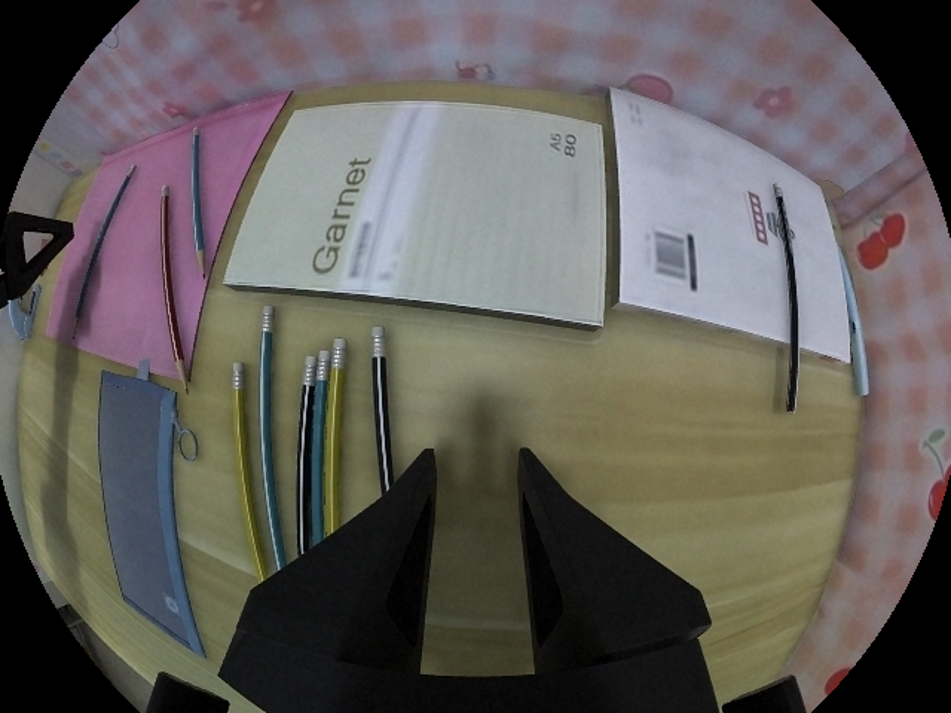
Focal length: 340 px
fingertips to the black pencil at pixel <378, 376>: 0.069m
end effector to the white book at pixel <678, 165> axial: 0.126m
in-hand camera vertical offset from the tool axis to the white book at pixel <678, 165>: up by 0.115m
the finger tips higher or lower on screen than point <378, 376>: lower
